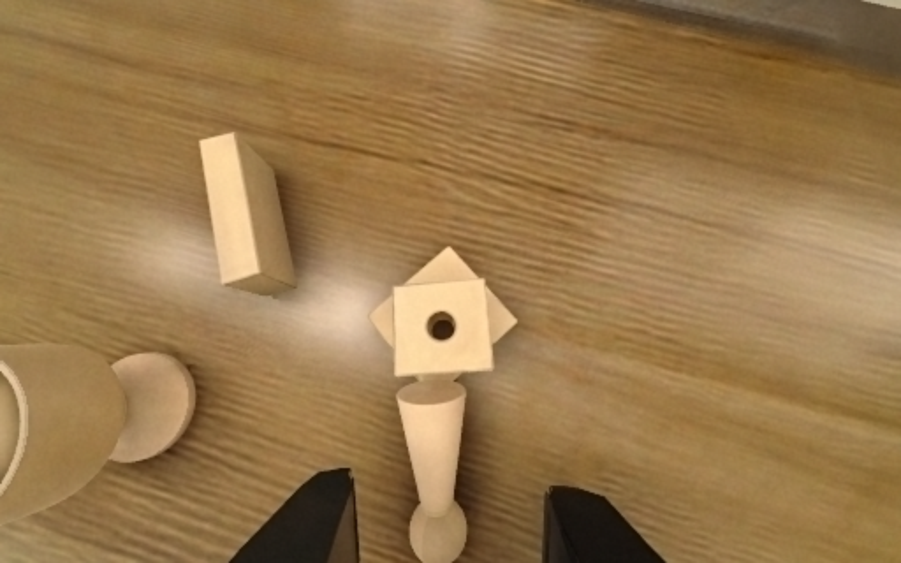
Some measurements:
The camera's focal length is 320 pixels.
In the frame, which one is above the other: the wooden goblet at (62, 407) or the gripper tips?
The wooden goblet at (62, 407)
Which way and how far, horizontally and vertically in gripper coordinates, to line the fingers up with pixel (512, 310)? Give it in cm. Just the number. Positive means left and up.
(-2.7, +2.9)
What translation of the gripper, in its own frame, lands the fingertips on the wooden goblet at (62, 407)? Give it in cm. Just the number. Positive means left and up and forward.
(+10.4, +1.7, +1.7)
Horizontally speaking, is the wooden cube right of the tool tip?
No
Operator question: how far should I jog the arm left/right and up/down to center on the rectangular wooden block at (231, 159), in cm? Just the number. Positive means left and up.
(+8.5, +9.1)
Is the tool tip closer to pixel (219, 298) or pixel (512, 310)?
pixel (512, 310)
